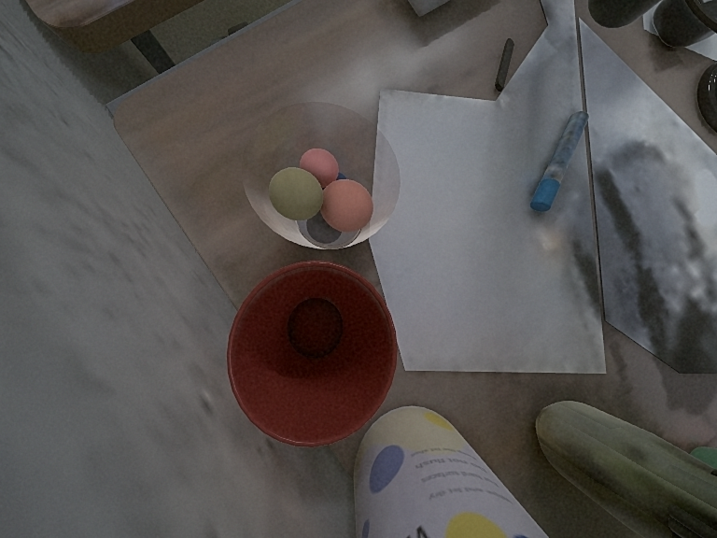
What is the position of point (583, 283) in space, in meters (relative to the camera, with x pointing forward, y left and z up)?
(0.270, -0.226, -0.014)

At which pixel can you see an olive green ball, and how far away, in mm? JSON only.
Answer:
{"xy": [297, 185], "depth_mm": 170}

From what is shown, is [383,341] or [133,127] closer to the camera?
[383,341]

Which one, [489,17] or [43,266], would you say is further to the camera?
[489,17]

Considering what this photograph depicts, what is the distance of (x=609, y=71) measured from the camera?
290 millimetres

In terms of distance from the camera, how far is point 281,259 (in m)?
0.254

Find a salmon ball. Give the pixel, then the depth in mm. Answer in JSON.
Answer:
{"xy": [347, 196], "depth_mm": 183}

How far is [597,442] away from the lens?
0.631ft

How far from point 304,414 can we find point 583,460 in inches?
8.22

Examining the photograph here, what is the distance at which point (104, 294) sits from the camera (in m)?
0.126

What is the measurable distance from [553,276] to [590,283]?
3.9 cm

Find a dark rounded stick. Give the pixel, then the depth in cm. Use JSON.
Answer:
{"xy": [506, 59], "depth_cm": 27.7}

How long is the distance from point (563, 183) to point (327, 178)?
24.9 centimetres

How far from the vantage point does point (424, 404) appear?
0.824 feet

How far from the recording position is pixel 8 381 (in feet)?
0.252

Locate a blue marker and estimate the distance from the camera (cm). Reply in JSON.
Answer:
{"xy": [562, 155], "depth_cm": 26.2}

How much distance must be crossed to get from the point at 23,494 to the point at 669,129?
1.694ft

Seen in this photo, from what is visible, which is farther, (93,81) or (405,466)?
(93,81)

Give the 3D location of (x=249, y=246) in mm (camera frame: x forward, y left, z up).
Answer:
(253, 102, 21)

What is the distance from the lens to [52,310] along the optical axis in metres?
0.100

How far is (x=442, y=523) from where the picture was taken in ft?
0.410
